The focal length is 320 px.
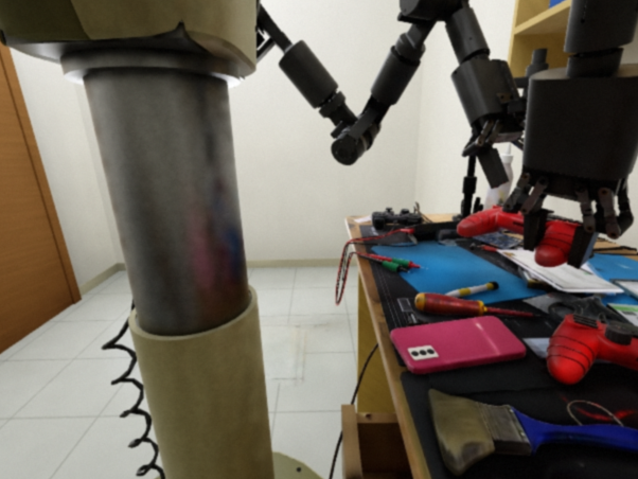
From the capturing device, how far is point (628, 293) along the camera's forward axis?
52.6 cm

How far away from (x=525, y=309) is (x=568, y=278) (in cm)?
13.0

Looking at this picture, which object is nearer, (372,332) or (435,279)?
(435,279)

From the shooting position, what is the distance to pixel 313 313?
2175 mm

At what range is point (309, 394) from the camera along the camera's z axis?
149.9cm

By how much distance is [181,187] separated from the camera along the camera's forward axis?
307 mm

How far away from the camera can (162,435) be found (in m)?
0.396

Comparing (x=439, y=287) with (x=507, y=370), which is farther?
(x=439, y=287)

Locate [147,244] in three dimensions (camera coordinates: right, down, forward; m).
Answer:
(-0.172, 0.005, 0.318)

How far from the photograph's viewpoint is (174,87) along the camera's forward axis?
283 mm

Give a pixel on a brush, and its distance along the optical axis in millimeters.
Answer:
(489, 430), 288 millimeters

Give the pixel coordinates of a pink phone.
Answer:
[454,353]

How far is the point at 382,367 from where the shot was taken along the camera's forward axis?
1.233 m

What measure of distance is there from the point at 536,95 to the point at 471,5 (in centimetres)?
176.5

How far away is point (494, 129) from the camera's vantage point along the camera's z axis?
47.0cm

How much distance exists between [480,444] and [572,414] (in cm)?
12.1

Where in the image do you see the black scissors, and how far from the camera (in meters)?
[583,303], 0.491 meters

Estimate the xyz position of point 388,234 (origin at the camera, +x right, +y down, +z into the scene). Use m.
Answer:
(0.187, -0.013, 0.865)

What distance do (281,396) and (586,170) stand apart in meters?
1.488

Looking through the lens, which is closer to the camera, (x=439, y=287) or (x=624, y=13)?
(x=624, y=13)
